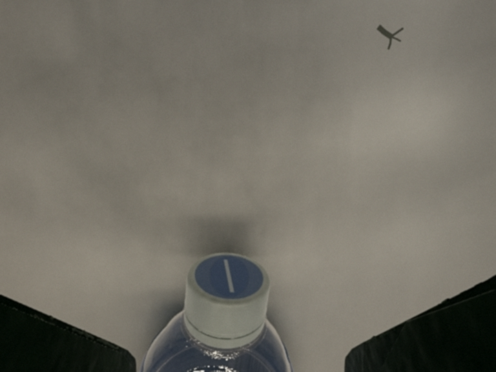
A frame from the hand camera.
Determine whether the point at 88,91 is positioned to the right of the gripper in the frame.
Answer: No.
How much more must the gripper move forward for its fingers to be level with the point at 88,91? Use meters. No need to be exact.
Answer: Roughly 0.04 m.
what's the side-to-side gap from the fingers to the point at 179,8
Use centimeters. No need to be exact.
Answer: 2 cm left or so.
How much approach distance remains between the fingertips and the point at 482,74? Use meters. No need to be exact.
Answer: That'd be 0.04 m.
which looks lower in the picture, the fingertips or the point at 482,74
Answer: The fingertips are lower in the picture.
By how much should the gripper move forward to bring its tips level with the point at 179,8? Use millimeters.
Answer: 34 mm more.
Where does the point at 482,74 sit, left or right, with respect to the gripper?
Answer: It's right for the point at 482,74.
